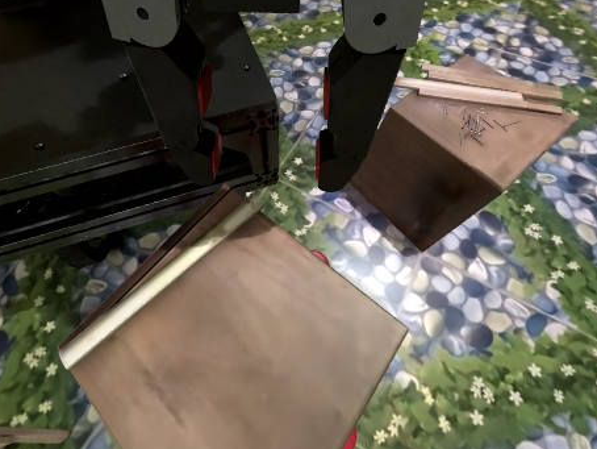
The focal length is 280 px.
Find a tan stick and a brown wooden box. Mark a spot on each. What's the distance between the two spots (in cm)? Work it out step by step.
Tan stick: pixel (437, 77), depth ≈ 53.0 cm
Brown wooden box: pixel (409, 182), depth ≈ 56.8 cm
Offset across the image ≈ 20.2 cm
Depth offset = 56.8 − 53.0 = 3.8 cm
Total distance = √(offset across the image² + depth offset²) = √(20.2² + 3.8²) = 20.6 cm
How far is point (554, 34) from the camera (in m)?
0.958
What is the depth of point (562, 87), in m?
0.851
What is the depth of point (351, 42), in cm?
14.8
